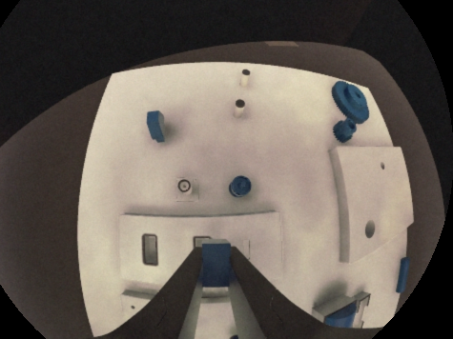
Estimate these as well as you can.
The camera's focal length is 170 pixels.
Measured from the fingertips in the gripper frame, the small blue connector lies 1.8 centimetres right, 2.2 centimetres up and 4.1 centimetres forward.
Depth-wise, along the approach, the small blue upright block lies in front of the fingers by 5.5 centimetres.
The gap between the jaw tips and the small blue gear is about 15.9 centimetres.
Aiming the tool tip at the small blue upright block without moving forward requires 4.0 centimetres left and 6.0 centimetres up.
